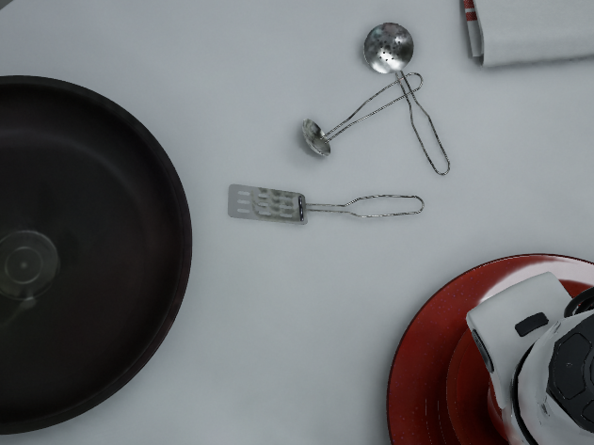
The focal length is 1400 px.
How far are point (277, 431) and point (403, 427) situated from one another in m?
0.110

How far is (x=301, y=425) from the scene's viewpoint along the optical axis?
1181 mm

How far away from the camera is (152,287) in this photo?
121.1cm

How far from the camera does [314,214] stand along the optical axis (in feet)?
4.054

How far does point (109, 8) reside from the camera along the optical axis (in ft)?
4.265

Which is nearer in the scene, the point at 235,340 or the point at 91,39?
the point at 235,340

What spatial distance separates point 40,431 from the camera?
1.187 m

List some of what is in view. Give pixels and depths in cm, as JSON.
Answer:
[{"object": "small steel ladle", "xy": [315, 136], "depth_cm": 125.1}, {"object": "small metal utensil", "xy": [297, 200], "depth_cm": 123.7}, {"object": "metal spoon", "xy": [371, 40], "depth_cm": 126.3}]

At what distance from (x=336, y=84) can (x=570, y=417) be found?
0.588 m

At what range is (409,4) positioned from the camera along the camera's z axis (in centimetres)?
129.2

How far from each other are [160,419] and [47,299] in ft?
0.476

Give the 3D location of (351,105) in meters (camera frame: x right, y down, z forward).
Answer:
(0.049, -0.106, 1.264)

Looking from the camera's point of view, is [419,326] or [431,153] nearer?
[419,326]

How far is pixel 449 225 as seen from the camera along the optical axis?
122.9 cm

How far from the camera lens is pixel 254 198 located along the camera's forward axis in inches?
48.79

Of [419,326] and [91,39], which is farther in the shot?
[91,39]

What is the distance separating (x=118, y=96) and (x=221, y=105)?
9.5cm

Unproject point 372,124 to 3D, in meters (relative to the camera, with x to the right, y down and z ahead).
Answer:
(0.068, -0.088, 1.259)
